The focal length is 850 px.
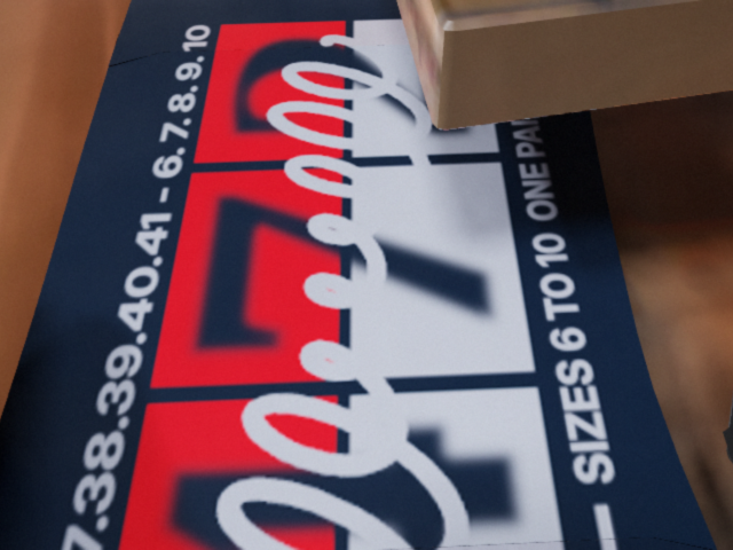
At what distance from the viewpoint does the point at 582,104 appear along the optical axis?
86mm

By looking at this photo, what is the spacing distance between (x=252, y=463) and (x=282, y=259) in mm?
30

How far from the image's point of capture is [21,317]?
0.130 metres

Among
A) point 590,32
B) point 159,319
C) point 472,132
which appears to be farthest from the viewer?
point 472,132

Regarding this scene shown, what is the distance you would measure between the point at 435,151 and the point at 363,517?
0.193ft

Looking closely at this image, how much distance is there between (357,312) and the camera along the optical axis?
0.106 meters

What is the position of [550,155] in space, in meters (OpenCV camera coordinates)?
(0.027, -0.018, 0.126)

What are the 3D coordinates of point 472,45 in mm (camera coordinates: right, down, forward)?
(10, -21, 77)

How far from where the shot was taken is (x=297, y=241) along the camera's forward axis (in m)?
0.114

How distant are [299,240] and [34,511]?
47 millimetres

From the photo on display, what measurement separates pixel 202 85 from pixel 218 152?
0.056 feet

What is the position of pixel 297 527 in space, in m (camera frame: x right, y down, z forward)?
(-0.007, 0.026, 0.088)

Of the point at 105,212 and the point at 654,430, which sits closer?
the point at 654,430

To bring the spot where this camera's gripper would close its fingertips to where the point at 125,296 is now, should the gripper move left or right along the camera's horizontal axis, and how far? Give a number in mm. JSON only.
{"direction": "left", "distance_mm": 29}

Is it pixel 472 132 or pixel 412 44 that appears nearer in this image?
pixel 412 44

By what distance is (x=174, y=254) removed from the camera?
0.113 metres

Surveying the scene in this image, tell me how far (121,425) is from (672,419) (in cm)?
7.4

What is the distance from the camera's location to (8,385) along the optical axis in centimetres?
12.2

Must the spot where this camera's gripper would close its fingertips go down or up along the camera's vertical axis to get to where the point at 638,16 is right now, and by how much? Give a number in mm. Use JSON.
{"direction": "up", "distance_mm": 32}

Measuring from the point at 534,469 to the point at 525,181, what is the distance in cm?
4.6

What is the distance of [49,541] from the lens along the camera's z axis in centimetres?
8.7

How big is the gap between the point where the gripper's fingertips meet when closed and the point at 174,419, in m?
0.023

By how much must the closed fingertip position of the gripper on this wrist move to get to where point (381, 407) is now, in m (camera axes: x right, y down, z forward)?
(0.003, 0.007, 0.006)

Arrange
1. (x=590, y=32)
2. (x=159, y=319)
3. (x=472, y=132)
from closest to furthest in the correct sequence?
(x=590, y=32)
(x=159, y=319)
(x=472, y=132)

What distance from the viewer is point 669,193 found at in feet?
0.484

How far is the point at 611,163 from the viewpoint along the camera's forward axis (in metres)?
0.153
